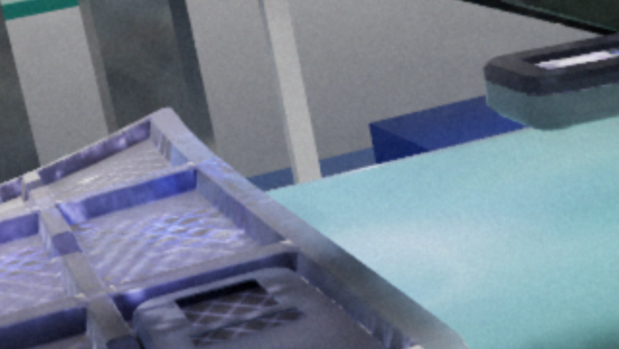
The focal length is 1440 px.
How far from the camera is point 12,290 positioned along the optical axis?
461 mm

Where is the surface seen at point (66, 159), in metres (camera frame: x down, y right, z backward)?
(-0.007, -0.109, -0.662)

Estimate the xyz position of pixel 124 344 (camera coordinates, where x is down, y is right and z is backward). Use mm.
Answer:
(42, -46, -362)

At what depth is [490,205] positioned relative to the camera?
0.610 m

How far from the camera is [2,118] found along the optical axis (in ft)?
2.815

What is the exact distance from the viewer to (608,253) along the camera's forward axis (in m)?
0.516

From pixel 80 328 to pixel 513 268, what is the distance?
0.182 metres

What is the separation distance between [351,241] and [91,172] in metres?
0.125

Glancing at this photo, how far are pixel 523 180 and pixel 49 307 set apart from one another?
11.44 inches

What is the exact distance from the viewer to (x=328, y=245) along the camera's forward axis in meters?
0.409

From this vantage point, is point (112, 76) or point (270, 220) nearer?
point (270, 220)

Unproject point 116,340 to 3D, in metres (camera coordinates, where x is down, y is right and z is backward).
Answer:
(0.041, -0.047, -0.362)

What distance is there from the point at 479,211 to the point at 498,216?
16mm

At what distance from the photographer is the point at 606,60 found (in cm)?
38.8

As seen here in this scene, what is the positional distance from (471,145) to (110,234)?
0.884 feet

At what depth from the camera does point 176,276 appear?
40.9cm

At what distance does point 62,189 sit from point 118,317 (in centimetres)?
24.7

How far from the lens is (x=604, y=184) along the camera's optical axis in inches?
23.91

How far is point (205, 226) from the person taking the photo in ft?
1.606
